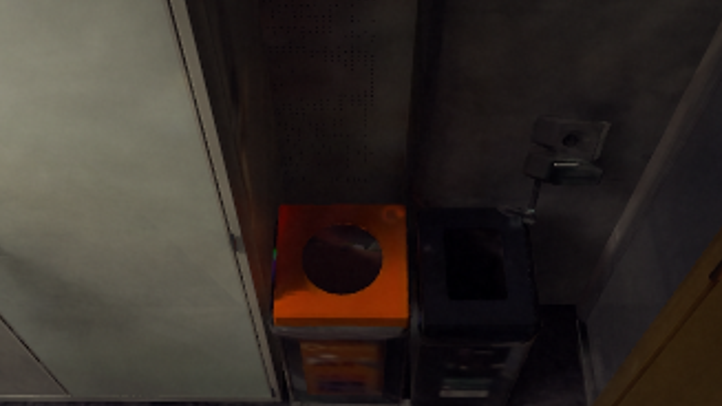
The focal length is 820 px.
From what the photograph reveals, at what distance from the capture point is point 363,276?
7.846 ft

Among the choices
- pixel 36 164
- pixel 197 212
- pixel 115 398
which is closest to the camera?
pixel 36 164

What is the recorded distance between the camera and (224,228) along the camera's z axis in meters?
1.64

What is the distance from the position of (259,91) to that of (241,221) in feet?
1.55

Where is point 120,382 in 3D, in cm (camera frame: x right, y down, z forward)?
(-71.3, 53.3, 237.8)

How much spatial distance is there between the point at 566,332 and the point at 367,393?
712mm

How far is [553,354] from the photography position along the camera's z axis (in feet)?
8.57

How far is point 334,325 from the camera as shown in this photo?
1973 mm

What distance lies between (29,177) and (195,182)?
1.001 feet

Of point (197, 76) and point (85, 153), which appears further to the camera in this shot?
point (85, 153)

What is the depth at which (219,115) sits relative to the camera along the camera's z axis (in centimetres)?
140.1

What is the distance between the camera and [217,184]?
1520 mm

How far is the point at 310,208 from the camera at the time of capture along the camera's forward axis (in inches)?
82.81

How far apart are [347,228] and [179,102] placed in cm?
93.8

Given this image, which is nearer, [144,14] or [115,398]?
[144,14]

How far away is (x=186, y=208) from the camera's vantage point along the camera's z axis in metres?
1.57

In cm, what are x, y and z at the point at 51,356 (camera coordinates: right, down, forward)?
(-85.2, 42.3, 220.5)

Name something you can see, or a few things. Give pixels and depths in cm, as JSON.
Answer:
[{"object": "orange bin", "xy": [354, 371], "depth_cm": 222.7}, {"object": "black bin", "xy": [517, 323], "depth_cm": 193.1}]
